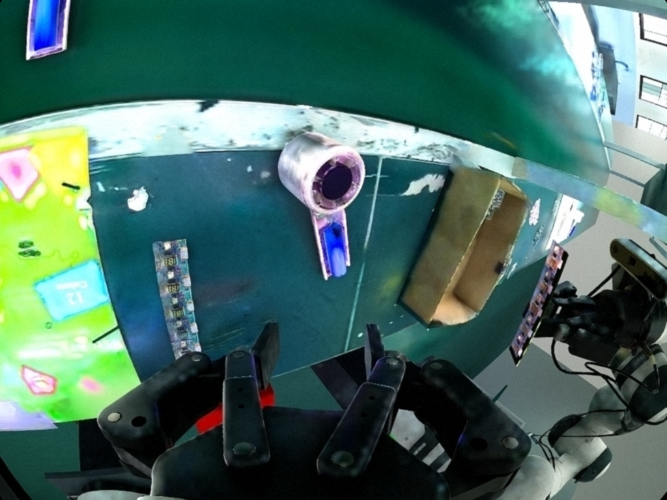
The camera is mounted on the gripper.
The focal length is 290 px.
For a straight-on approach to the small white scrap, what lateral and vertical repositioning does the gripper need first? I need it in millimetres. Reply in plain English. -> 146 mm to the left and 88 mm up in the gripper's frame.
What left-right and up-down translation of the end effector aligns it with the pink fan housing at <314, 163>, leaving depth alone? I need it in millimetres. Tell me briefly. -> 9 mm to the left and 105 mm up, roughly.
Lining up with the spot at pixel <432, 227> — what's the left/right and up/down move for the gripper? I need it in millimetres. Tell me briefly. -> I'd say 141 mm to the right and 38 mm up.
